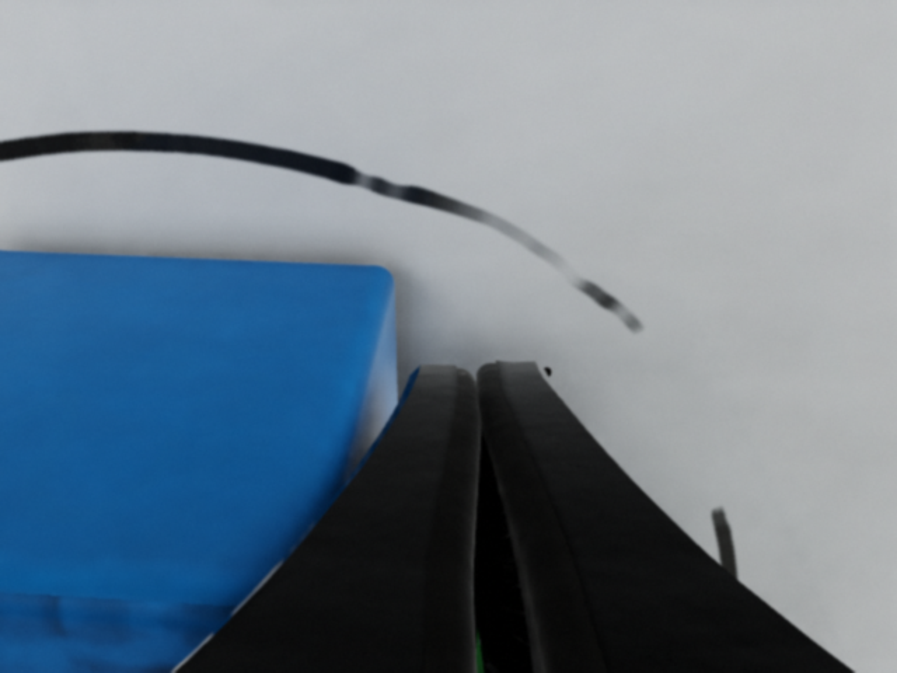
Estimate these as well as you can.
(1) In this wrist-cam shot, is the spot at [261, 9] right of the fingers? True or false?
Solution: false
(2) Which way and how far, horizontally and vertically, to line the fingers up with the spot at [303, 49]?
Solution: 18 mm to the left / 38 mm up
(3) What's the depth of the spot at [261, 9] in this frame?
Solution: 74 mm
(4) Sideways distance, fingertips to the spot at [115, 133]?
Solution: 39 mm to the left
(5) What forward distance along the tool axis separates the fingertips from the spot at [115, 133]?
Solution: 17 mm
